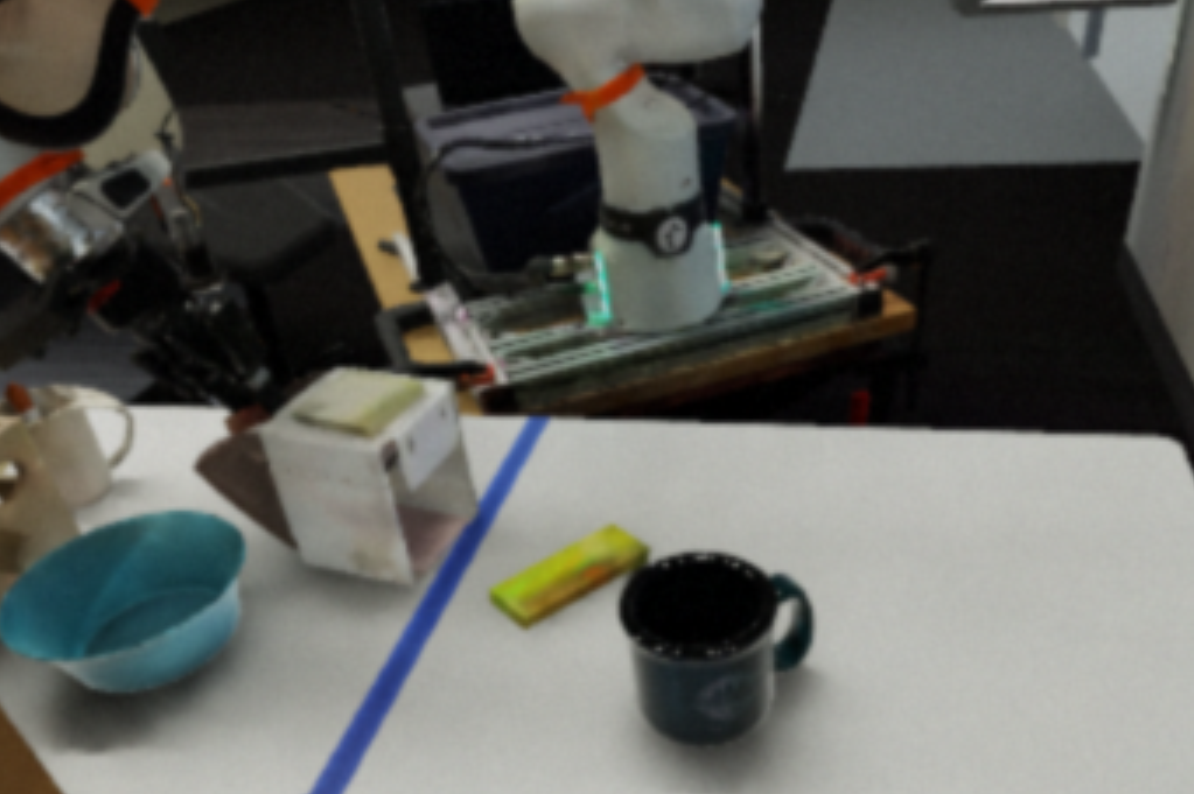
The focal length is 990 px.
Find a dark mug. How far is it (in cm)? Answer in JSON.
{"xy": [688, 606], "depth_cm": 70.5}
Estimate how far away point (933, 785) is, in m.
0.63
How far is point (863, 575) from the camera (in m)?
0.80
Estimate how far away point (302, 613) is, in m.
0.82
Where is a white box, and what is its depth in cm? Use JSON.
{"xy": [372, 505], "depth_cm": 78.5}
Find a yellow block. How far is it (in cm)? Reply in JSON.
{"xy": [611, 543], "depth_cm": 83.5}
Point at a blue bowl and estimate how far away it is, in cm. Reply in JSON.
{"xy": [183, 596], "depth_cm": 84.5}
